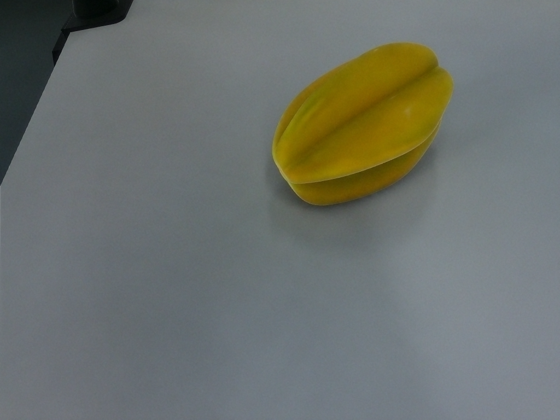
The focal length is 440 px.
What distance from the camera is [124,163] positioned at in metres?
0.307

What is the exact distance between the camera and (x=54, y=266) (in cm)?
25.4

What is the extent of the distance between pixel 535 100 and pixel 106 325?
11.34 inches

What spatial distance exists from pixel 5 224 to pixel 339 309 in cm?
22.4

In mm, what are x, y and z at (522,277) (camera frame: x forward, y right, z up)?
(203, 112, -31)

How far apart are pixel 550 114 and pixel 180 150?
0.239 metres

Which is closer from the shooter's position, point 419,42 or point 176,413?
point 176,413

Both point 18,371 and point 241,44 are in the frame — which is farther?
point 241,44

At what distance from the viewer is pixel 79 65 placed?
1.360 feet

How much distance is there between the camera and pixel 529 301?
0.195 meters

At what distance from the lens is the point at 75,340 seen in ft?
0.720

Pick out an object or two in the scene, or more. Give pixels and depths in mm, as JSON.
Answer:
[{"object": "yellow star fruit", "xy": [372, 132], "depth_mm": 215}]

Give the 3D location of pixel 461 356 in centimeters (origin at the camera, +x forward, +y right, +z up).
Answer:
(18.5, 7.6, -6.2)

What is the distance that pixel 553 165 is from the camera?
0.244 m

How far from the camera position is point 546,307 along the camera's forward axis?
0.631ft

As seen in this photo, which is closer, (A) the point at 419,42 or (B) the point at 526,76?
(B) the point at 526,76

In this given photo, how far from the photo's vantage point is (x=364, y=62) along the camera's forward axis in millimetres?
217

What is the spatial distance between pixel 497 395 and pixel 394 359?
1.60 inches
